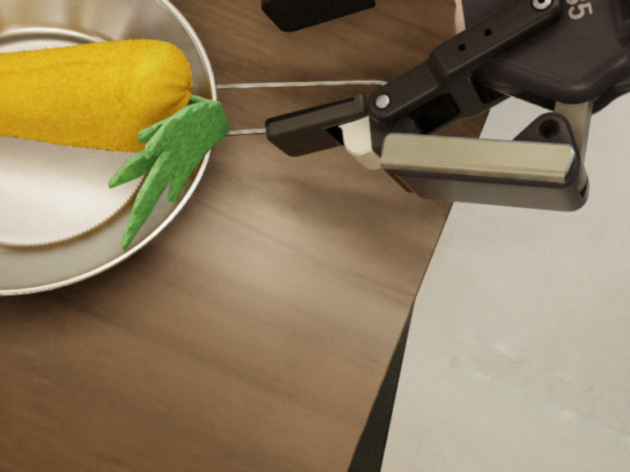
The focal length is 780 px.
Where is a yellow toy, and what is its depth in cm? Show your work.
Position in the image: (11, 92)
Edge pixels: (8, 51), (190, 175)
Span in pixels = √((190 - 8)² + (175 - 51)²) = 220 px
Real span ≈ 7.7 cm
Distance = focal length · real span / span in pixels = 780 · 7.7 / 220 = 27.3 cm
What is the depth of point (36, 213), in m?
0.287
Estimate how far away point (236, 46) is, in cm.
32.3
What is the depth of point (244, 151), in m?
0.307
